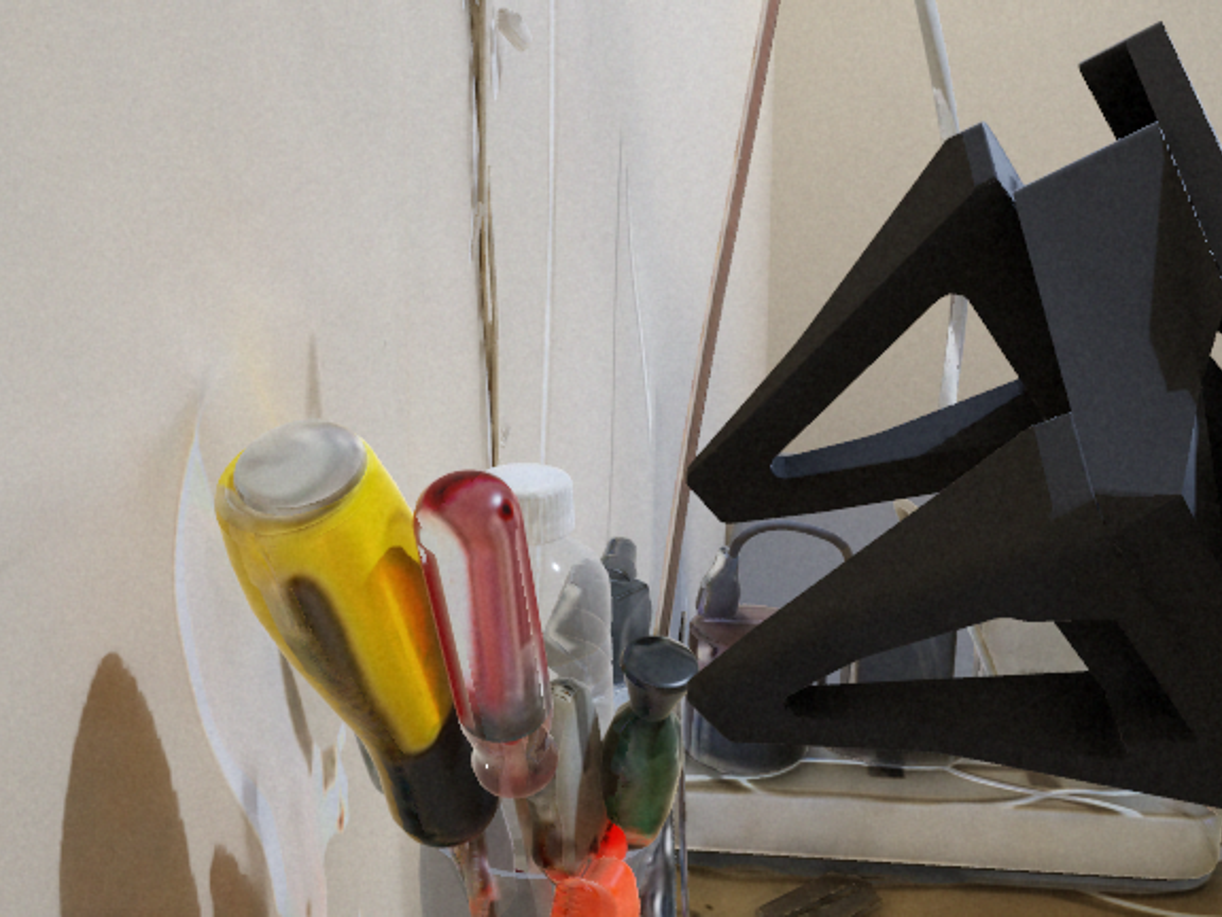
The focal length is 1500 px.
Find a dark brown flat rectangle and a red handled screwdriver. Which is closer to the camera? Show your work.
Dark brown flat rectangle: at (824, 881), depth ≈ 53.5 cm
Red handled screwdriver: at (491, 671), depth ≈ 28.4 cm
Depths: 28.4 < 53.5
Answer: red handled screwdriver
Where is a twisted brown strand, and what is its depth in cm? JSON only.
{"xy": [480, 43], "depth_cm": 52.8}
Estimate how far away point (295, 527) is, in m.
0.26
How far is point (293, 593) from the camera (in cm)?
26.7
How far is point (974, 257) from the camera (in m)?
0.24
